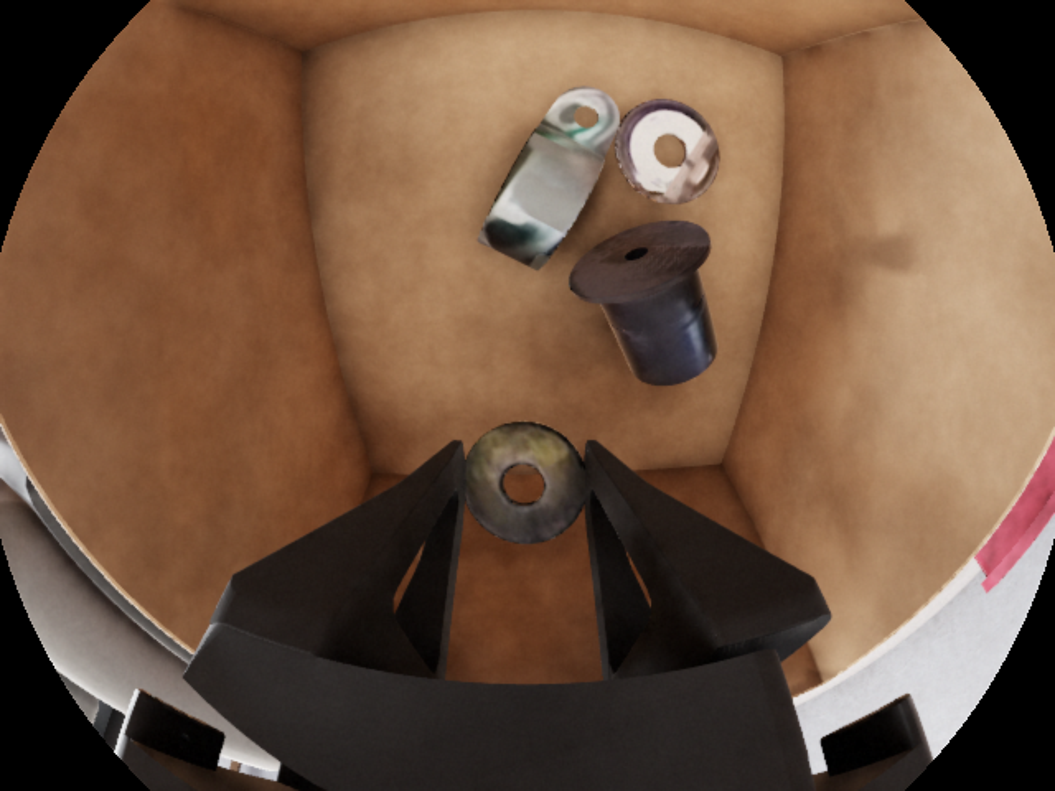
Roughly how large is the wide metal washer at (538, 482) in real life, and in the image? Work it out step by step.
True size ≈ 3.5 cm
Edge pixels: (466, 482), (585, 482)
Size in pixels = 585 - 466 = 119 px
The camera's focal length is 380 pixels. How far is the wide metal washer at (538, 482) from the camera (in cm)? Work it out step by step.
Depth = focal length * true size / size in pixels = 380 * 3.5 / 119 = 11.2 cm
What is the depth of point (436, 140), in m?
0.11
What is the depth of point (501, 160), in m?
0.11
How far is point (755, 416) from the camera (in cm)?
15.2
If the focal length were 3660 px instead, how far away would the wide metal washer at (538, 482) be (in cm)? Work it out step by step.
Depth = focal length * true size / size in pixels = 3660 * 3.5 / 119 = 107.6 cm
